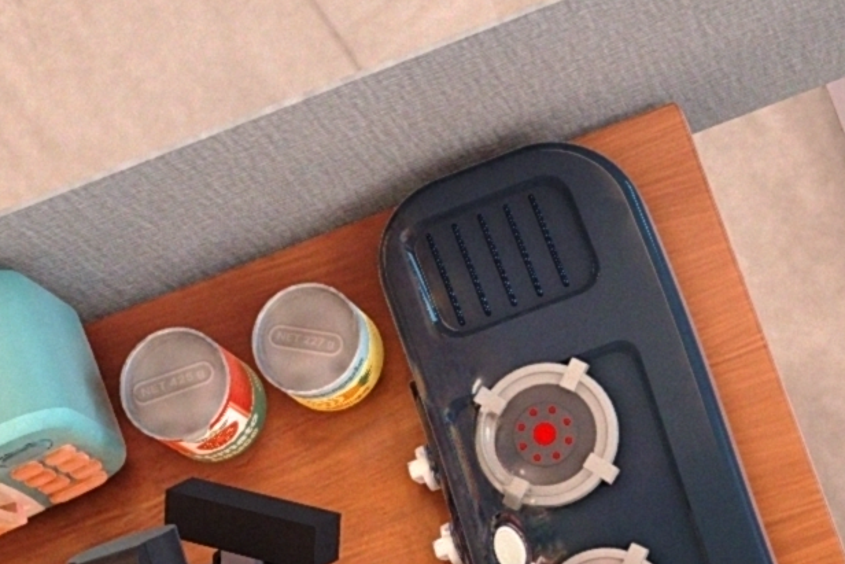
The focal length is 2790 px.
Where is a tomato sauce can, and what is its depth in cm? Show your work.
Pixel: (158, 397)
Edges: (167, 444), (220, 345)
Apparent span = sqrt((220 - 167)**2 + (444 - 345)**2) = 112 px
True span ~ 6.4 cm
Distance = focal length * true span / apparent span = 2790 * 6.4 / 112 = 159.4 cm
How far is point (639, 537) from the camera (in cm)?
155.2
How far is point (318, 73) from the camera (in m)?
2.491
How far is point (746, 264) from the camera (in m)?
2.355
